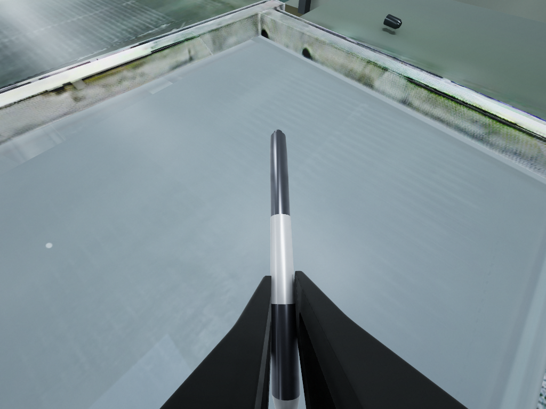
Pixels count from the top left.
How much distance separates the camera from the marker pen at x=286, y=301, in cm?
Measured from the camera, the marker pen at x=286, y=301 is 6.8cm away.
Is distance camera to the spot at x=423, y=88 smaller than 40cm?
yes
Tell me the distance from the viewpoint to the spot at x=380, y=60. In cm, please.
In camera coordinates, the spot at x=380, y=60 has a depth of 19.3cm.
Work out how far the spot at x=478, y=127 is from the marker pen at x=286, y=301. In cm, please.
In the real scene, the spot at x=478, y=127 and the marker pen at x=286, y=301 are separated by 23.7cm, point to point.
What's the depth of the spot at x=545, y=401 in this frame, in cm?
The spot at x=545, y=401 is at a depth of 8.9cm.
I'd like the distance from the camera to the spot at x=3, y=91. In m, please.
The spot at x=3, y=91 lies at roughly 0.165m from the camera.
